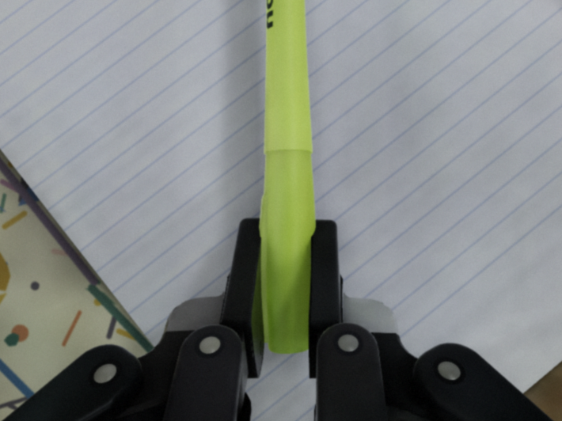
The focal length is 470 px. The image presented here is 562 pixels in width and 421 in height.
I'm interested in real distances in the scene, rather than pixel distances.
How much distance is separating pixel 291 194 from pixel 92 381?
0.195 feet

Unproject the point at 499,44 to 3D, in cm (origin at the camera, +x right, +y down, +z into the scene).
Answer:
(7.5, -5.7, 15.5)

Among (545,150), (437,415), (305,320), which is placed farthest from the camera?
(545,150)

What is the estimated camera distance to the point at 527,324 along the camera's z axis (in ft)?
0.514

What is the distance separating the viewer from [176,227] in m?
0.159

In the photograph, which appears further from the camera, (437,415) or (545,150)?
(545,150)

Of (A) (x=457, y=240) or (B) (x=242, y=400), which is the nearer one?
(B) (x=242, y=400)

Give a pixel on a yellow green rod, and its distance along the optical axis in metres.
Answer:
(283, 198), 0.120 metres

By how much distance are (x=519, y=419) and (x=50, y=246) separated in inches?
5.95

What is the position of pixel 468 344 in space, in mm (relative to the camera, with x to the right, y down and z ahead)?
(63, 45, 157)

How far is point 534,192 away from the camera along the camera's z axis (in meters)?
0.155

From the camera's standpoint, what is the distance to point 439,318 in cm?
15.7

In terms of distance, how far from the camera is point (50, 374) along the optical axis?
0.170 metres

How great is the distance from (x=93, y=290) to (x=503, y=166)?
0.482 ft

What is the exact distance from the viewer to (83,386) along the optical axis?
0.088 meters

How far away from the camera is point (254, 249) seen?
0.390 feet

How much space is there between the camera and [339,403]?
0.083m

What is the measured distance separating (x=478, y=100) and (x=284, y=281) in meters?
0.093
